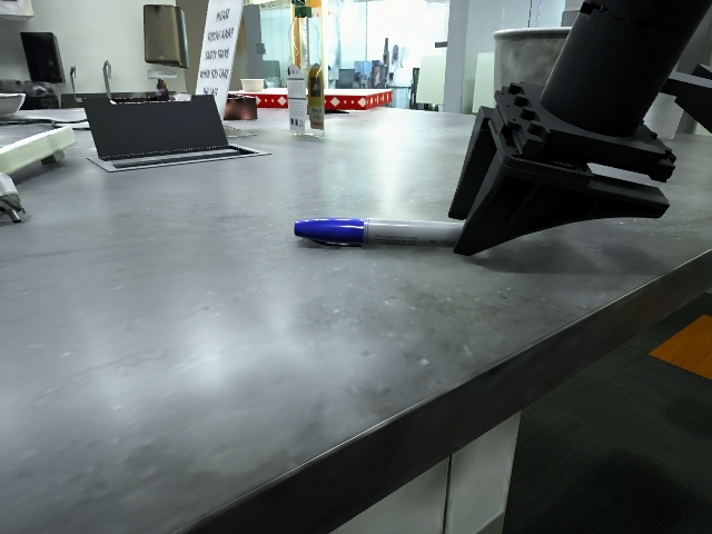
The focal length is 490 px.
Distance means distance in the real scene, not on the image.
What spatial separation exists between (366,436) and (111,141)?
2.279ft

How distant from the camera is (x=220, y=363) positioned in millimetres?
214

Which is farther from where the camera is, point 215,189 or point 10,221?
point 215,189

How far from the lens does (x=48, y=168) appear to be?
2.069ft

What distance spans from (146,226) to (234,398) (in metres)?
0.257

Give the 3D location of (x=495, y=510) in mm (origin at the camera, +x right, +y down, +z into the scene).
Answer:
(301, 525, 1052)

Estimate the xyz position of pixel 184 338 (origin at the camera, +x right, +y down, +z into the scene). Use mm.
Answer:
(-82, 34, 233)

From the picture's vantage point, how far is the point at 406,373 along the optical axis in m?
0.207

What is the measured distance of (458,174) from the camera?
0.600m

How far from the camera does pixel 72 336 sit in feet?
0.770

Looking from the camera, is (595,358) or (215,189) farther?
(215,189)

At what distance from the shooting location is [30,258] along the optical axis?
33.1 centimetres

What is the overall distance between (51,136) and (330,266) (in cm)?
50.4

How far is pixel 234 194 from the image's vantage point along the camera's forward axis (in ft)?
1.649

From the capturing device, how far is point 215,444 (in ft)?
0.549

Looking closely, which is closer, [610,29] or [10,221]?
[610,29]

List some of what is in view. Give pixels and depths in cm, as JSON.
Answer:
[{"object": "black outlet lid", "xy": [102, 118], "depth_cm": 71.3}, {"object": "marker", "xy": [401, 229], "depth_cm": 34.1}, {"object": "pizza box", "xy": [352, 99], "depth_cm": 152.6}, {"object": "white power strip", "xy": [27, 156], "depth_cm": 56.6}]

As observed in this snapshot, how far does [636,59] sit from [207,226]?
12.31 inches
